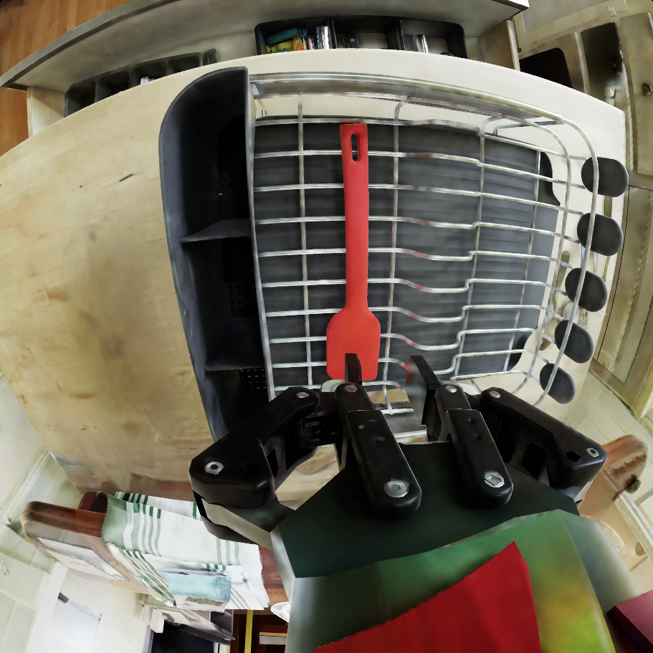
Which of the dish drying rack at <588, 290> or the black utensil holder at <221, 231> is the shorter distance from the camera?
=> the black utensil holder
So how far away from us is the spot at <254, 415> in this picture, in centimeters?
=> 10.1 centimeters
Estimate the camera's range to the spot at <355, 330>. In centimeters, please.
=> 32.2 centimeters
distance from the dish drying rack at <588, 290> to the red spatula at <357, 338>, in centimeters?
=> 25.4 centimeters
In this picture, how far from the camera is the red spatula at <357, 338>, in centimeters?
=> 32.6 centimeters
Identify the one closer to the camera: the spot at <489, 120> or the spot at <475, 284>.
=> the spot at <489, 120>
